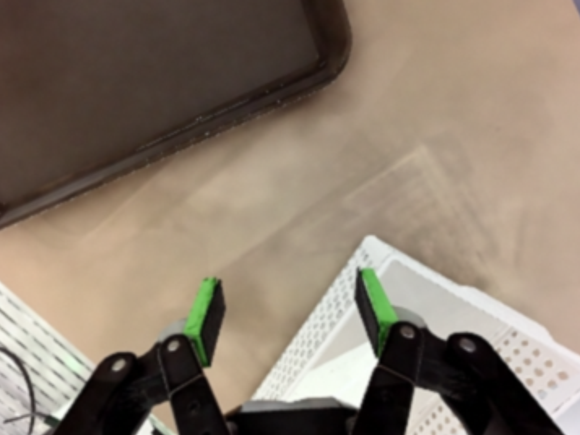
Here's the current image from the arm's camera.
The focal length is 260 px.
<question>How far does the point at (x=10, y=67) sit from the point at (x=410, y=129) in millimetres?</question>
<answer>approx. 361 mm</answer>
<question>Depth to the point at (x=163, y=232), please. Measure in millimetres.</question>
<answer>approx. 270 mm</answer>
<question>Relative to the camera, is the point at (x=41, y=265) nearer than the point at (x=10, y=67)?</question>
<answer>no</answer>
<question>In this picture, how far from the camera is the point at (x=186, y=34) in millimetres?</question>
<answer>approx. 213 mm</answer>
